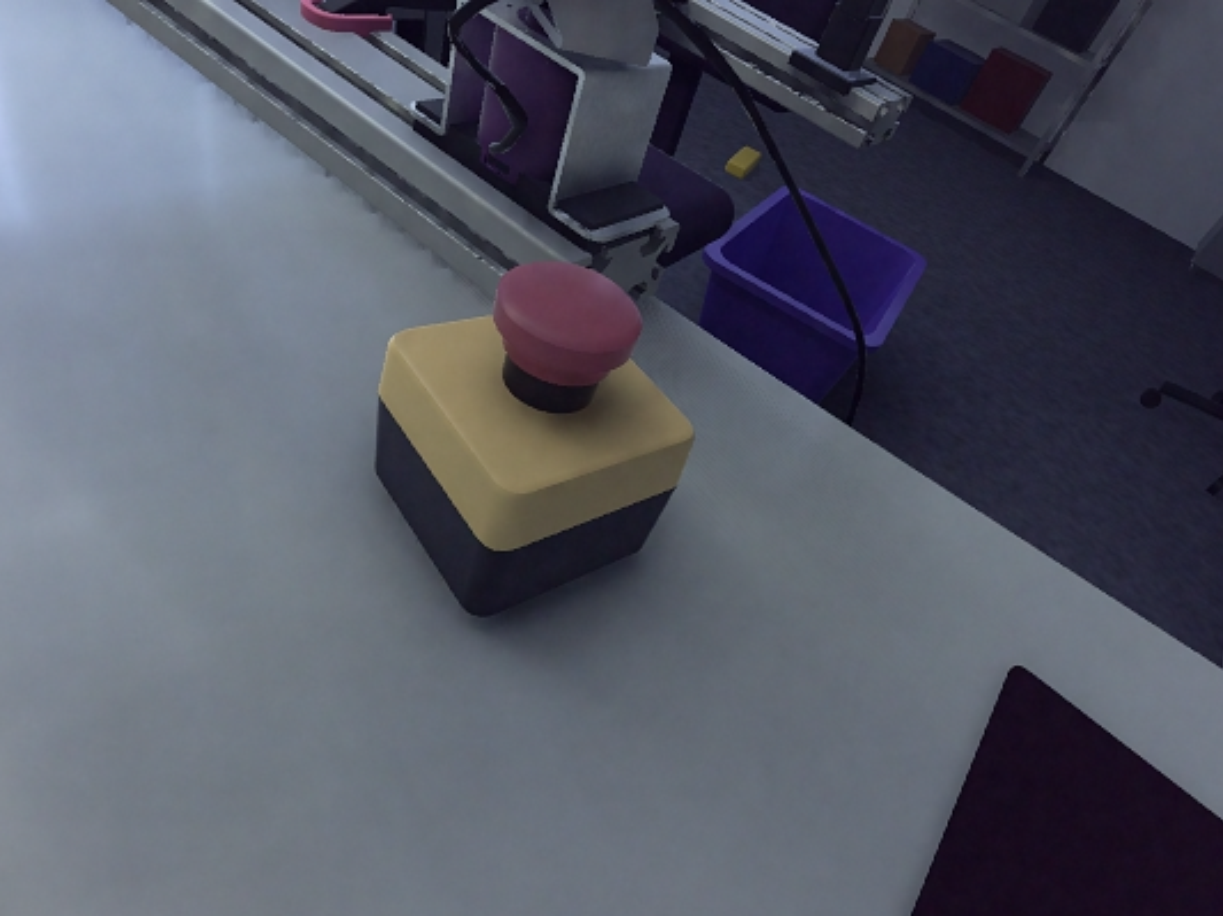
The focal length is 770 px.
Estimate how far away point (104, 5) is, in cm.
42.4
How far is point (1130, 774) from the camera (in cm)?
26.7
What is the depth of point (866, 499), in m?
0.332
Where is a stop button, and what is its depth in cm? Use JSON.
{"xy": [492, 418], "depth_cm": 20.8}
